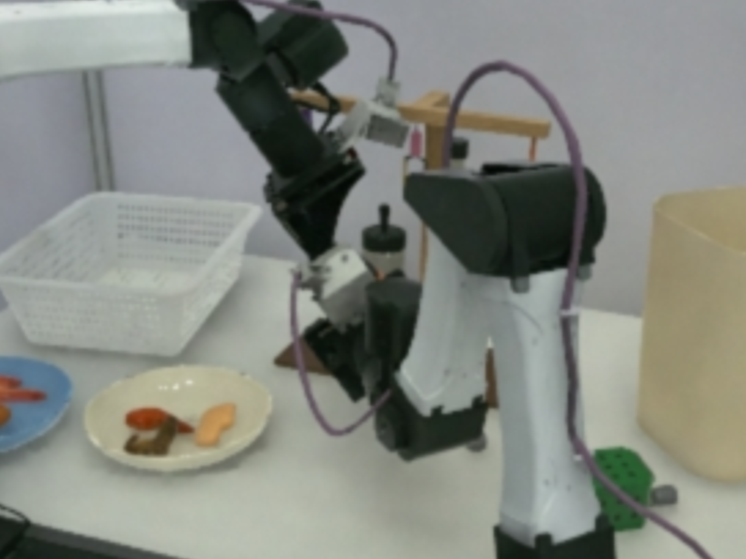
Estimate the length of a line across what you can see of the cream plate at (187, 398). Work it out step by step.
Actual size: about 20.0 cm
Edges: (85, 428), (271, 407)
Apparent size = sqrt((271 - 85)^2 + (428 - 407)^2) = 187 px
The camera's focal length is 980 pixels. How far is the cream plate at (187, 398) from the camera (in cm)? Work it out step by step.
Distance = focal length * actual size / apparent size = 980 * 20.0 / 187 = 104.8 cm
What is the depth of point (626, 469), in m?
0.975
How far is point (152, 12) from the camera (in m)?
0.829
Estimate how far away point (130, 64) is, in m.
0.839
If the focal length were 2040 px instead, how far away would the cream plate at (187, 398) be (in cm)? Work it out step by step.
Distance = focal length * actual size / apparent size = 2040 * 20.0 / 187 = 218.2 cm
